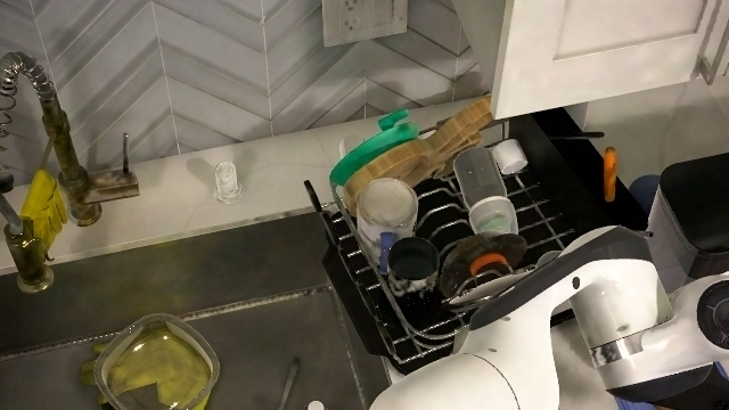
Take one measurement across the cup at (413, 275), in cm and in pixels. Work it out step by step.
True size ≈ 10.6 cm
Edges: (413, 236), (413, 313)
Apparent size = 313 - 236 = 77 px
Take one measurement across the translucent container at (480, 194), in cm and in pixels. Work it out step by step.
True size ≈ 6.1 cm
Edges: (463, 200), (505, 187)
Apparent size = sqrt((505 - 463)^2 + (200 - 187)^2) = 44 px
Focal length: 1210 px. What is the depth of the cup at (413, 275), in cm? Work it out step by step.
Distance = focal length * true size / apparent size = 1210 * 10.6 / 77 = 166.6 cm
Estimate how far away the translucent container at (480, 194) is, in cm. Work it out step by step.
Distance = focal length * true size / apparent size = 1210 * 6.1 / 44 = 167.8 cm
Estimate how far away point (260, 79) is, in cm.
177.4
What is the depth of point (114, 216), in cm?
179.4
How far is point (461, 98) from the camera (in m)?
1.94
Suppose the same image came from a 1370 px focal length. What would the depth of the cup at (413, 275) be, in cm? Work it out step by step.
Distance = focal length * true size / apparent size = 1370 * 10.6 / 77 = 188.6 cm
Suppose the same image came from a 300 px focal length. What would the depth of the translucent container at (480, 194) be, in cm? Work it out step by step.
Distance = focal length * true size / apparent size = 300 * 6.1 / 44 = 41.6 cm
